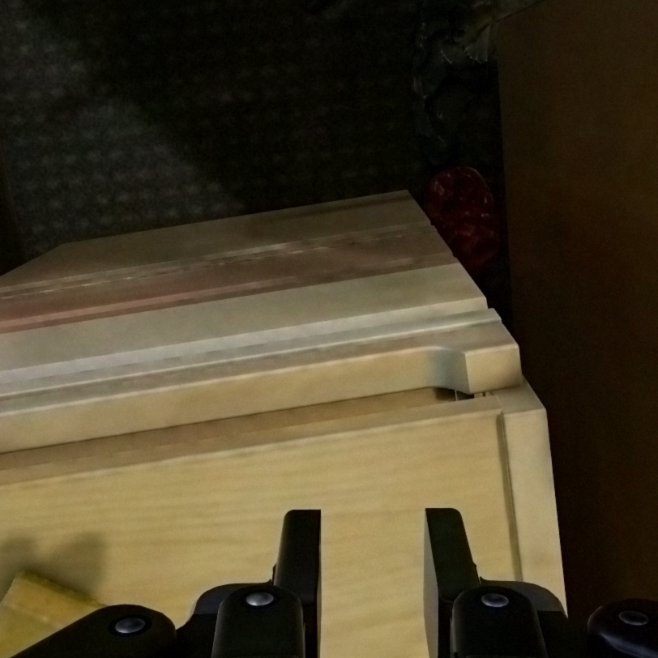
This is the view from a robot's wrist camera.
- deeper object, the crumpled plastic bag at column 459, row 62 vs the spot at pixel column 368, row 647: the crumpled plastic bag at column 459, row 62
- closer to camera (the spot at pixel column 506, row 117 vs the spot at pixel column 176, row 131): the spot at pixel column 506, row 117
- depth reading for the spot at pixel column 649, row 345: 50.3 cm
- closer to viewer the spot at pixel column 44, row 324 vs the spot at pixel column 519, row 433: the spot at pixel column 519, row 433
- depth of the spot at pixel column 106, row 428: 38.4 cm
